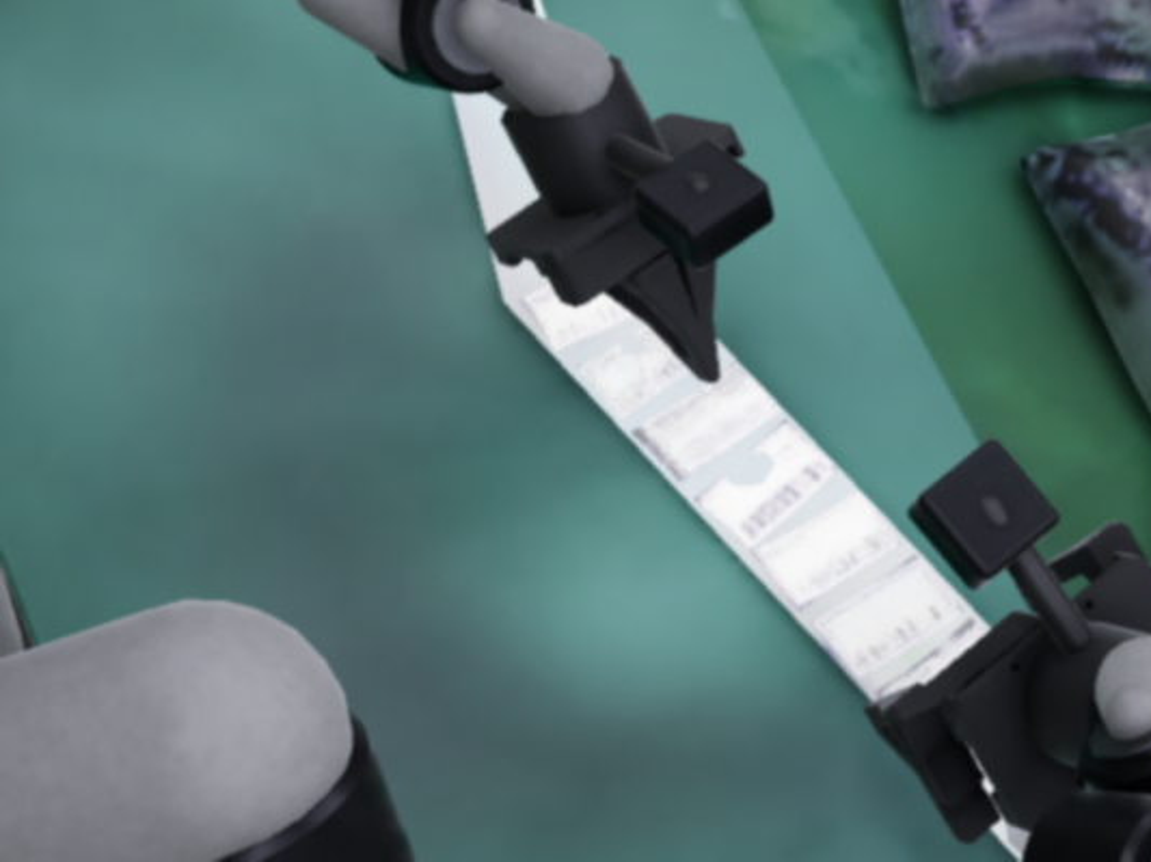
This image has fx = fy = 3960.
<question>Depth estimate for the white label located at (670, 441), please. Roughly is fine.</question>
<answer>173 cm</answer>
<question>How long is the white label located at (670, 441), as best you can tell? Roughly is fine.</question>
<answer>6 cm</answer>
